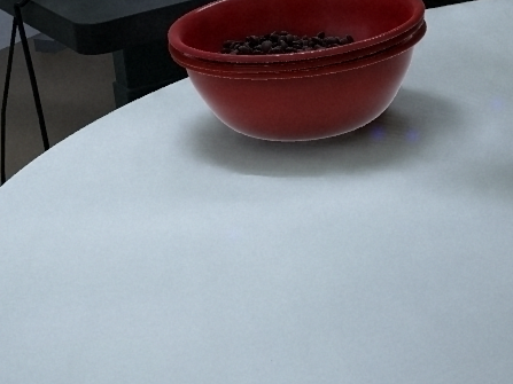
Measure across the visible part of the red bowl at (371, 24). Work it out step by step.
Physical size ≈ 16.2 cm
Edge pixels: (167, 37), (424, 9)
Size in pixels = √((424 - 167)² + (37 - 9)²) = 259 px
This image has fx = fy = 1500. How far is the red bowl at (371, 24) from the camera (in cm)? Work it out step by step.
Depth = focal length · physical size / size in pixels = 1500 · 16.2 / 259 = 93.8 cm
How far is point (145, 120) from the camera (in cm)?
100.6
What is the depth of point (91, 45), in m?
1.124
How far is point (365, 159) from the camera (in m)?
0.893
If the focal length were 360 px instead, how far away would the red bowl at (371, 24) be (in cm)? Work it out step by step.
Depth = focal length · physical size / size in pixels = 360 · 16.2 / 259 = 22.5 cm
